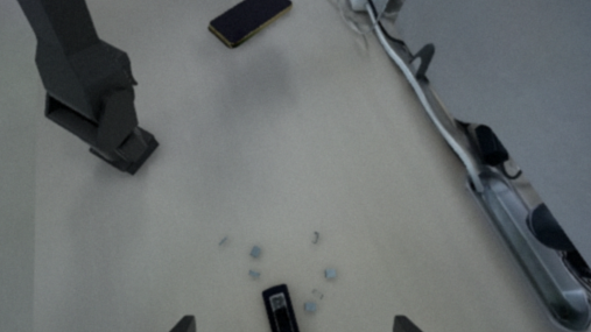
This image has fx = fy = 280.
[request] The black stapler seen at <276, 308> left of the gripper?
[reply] yes
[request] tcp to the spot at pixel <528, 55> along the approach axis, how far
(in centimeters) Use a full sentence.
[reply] Only counting the approach direction, the spot at pixel <528, 55> is forward of the fingertip plane by 23.4 cm.
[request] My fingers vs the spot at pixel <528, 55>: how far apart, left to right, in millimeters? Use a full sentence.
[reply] The TCP must translate sideways to align with the spot at pixel <528, 55>, by 271 mm to the right.
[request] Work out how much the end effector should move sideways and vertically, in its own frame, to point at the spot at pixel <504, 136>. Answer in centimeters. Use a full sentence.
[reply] Move the gripper 28.7 cm to the right and 2.8 cm up.
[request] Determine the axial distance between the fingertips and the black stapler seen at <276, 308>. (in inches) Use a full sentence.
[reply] Along the gripper's pointing direction, the black stapler seen at <276, 308> lies ahead of the fingertips by 6.4 in.
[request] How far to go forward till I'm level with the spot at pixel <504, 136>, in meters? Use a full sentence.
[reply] Projected onto the approach axis, the distance from the fingertips to the spot at pixel <504, 136> comes to 0.262 m.
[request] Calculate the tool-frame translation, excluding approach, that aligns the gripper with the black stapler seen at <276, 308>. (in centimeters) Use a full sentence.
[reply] The gripper should go 1.2 cm to the left and 15.3 cm down.
